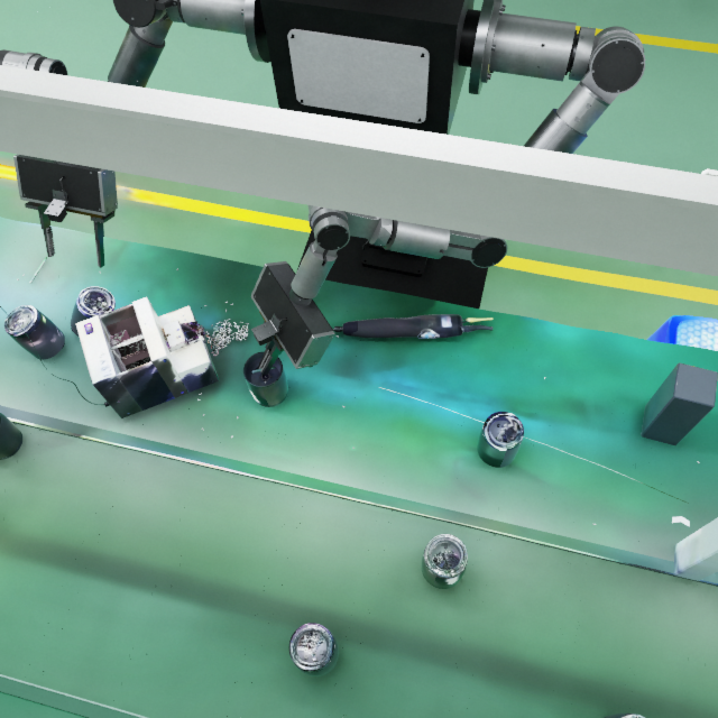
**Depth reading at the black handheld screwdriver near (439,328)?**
Approximately 1.35 m

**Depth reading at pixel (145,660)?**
Approximately 1.14 m

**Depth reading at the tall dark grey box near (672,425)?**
Approximately 1.20 m

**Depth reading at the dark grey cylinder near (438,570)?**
Approximately 1.09 m

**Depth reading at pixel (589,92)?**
Approximately 1.03 m

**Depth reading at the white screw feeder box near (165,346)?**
Approximately 1.24 m

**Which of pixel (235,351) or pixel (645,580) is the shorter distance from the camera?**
Pixel (645,580)

